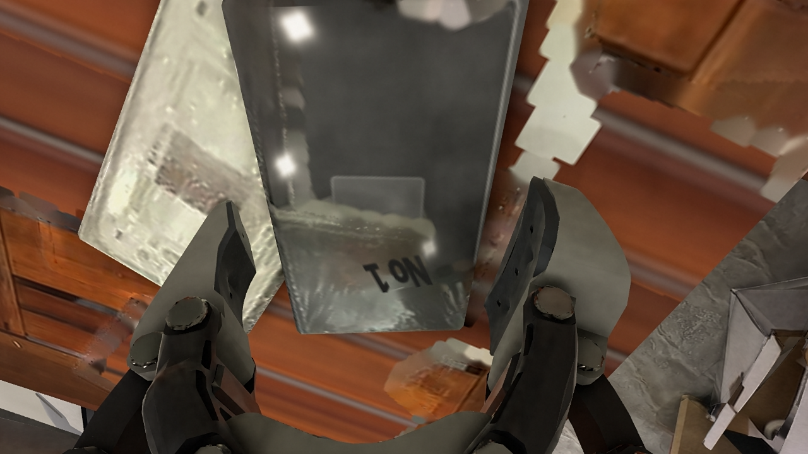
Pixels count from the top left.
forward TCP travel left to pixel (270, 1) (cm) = 0.7
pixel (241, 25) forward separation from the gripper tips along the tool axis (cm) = 0.6
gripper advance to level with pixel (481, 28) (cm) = 0.6
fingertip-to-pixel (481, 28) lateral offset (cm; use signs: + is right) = 2.9
